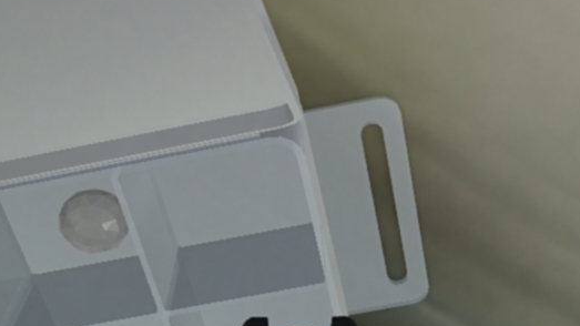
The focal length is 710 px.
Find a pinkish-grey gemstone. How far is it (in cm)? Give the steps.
Position in the image: (94, 234)
Edge pixels: (80, 191), (103, 253)
Size in the image = √((103 - 80)² + (253 - 191)²) = 66 px
Physical size ≈ 1.3 cm
Distance from the camera = focal length × physical size / size in the image = 710 × 1.3 / 66 = 14.0 cm
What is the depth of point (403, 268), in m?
0.16
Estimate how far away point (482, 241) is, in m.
0.15
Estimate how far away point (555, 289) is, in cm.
16.0
